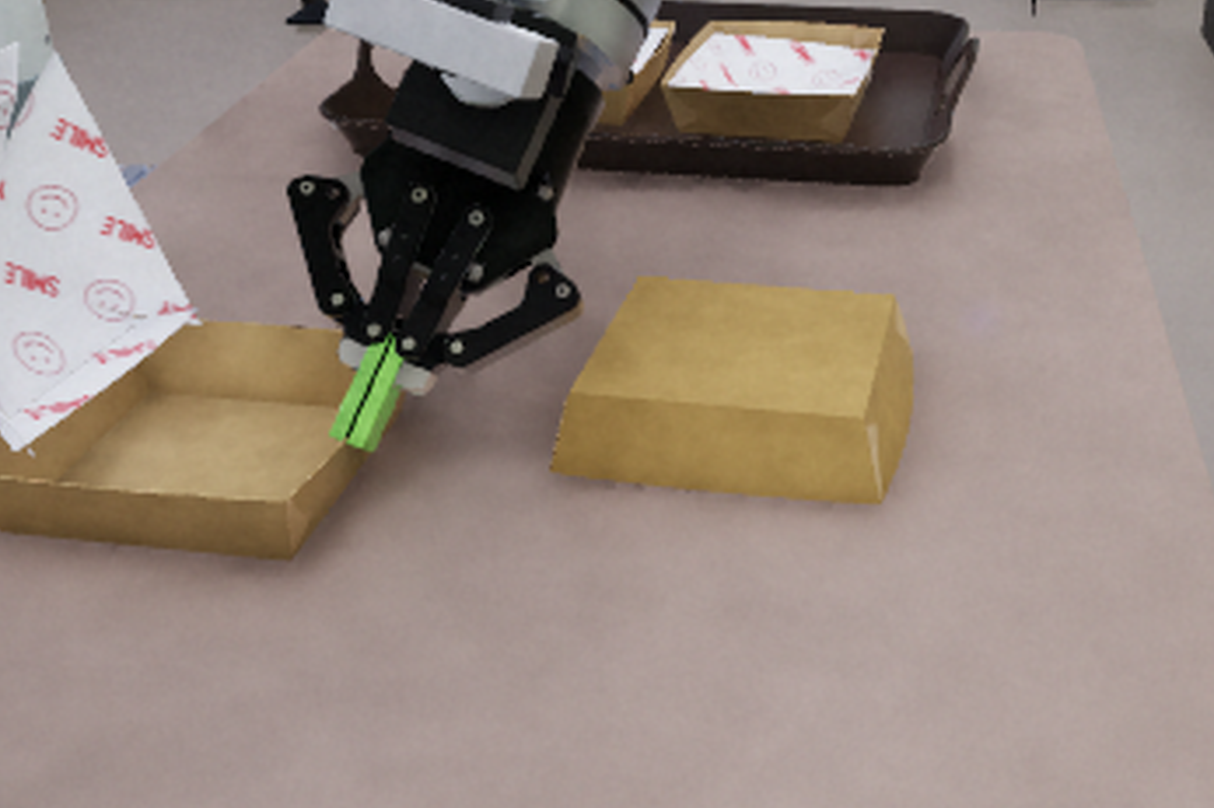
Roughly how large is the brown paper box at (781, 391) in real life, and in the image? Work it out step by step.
Actual size ≈ 14.8 cm
Edge pixels: (577, 376), (912, 402)
Apparent size = √((912 − 577)² + (402 − 376)²) = 336 px
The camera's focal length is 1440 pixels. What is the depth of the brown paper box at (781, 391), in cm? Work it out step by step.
Distance from the camera = focal length × actual size / apparent size = 1440 × 14.8 / 336 = 63.4 cm
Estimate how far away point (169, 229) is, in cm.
82.7
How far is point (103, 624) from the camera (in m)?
0.525
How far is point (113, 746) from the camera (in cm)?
47.2
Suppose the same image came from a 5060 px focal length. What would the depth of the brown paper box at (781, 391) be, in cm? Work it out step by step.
Distance from the camera = focal length × actual size / apparent size = 5060 × 14.8 / 336 = 222.9 cm
